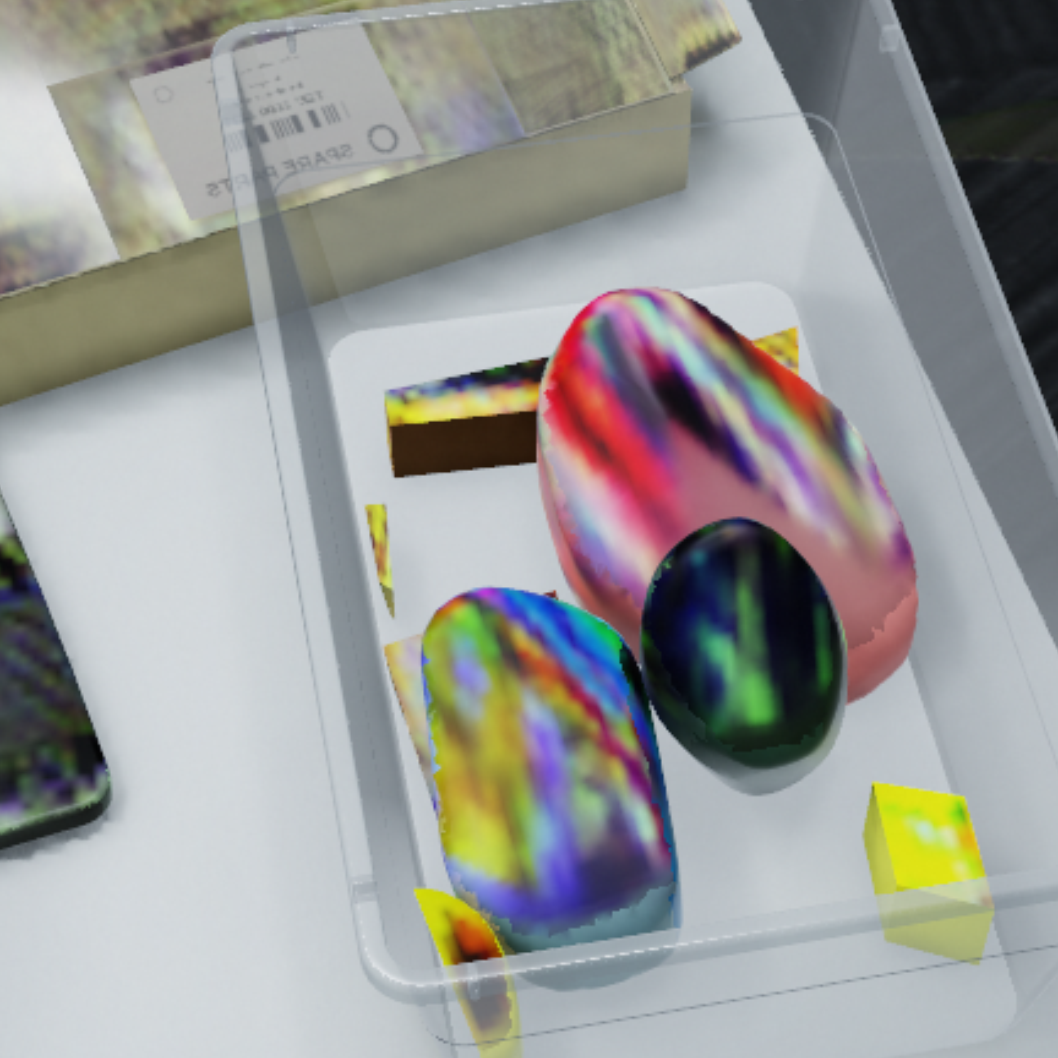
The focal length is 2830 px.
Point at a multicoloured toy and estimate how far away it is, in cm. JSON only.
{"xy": [542, 846], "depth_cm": 73.6}
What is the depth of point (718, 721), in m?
0.743
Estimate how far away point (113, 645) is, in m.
0.826
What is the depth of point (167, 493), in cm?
86.2
